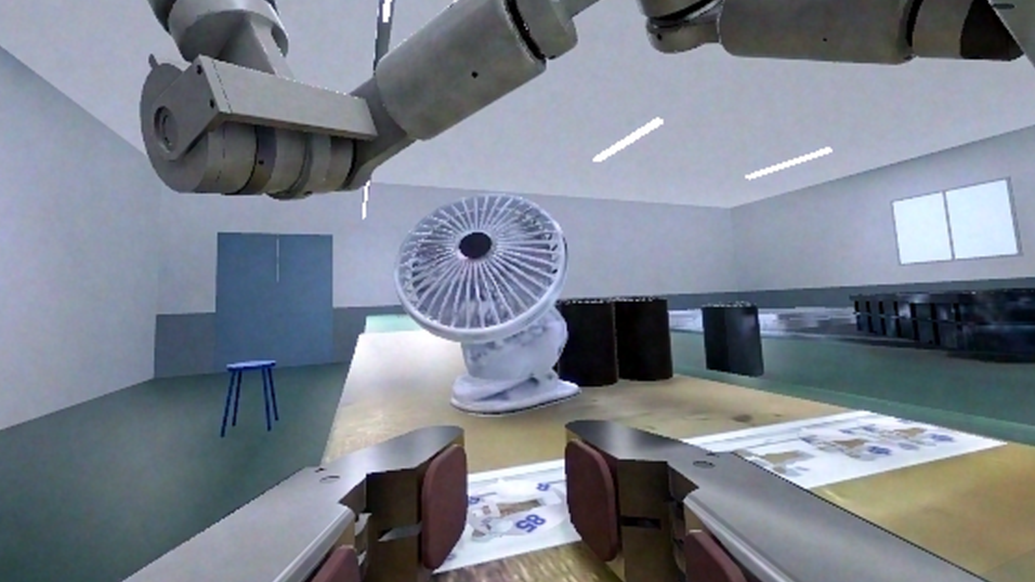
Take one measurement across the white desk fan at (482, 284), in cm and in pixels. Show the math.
Actual size: about 18.8 cm
Endpoints: (474, 195), (495, 416)
Size in the image = sqrt((495 - 474)^2 + (416 - 195)^2) = 222 px
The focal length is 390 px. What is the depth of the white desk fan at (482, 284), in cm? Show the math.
Distance = focal length * actual size / size in the image = 390 * 18.8 / 222 = 33.0 cm
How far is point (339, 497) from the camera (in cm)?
8.9
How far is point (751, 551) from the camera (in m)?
0.063
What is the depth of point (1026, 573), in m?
0.111
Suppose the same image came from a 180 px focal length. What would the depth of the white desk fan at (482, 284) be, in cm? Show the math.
Distance = focal length * actual size / size in the image = 180 * 18.8 / 222 = 15.2 cm
